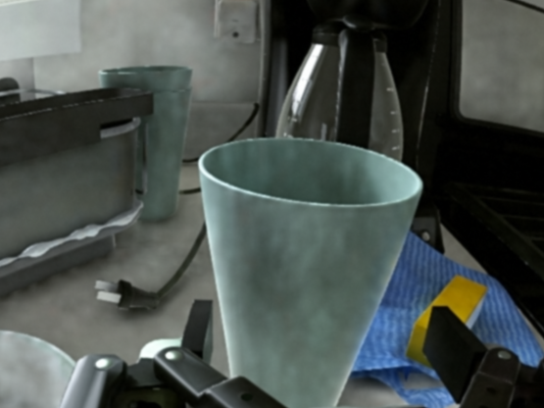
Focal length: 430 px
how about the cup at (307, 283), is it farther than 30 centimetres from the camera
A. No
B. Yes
A
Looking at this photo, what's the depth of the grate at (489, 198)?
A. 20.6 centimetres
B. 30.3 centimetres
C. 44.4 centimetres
C
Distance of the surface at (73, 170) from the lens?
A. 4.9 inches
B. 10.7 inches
B
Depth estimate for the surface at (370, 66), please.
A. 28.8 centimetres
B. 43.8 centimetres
A
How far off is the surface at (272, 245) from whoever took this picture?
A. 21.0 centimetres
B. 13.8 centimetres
B
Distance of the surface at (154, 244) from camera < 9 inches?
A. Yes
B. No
B
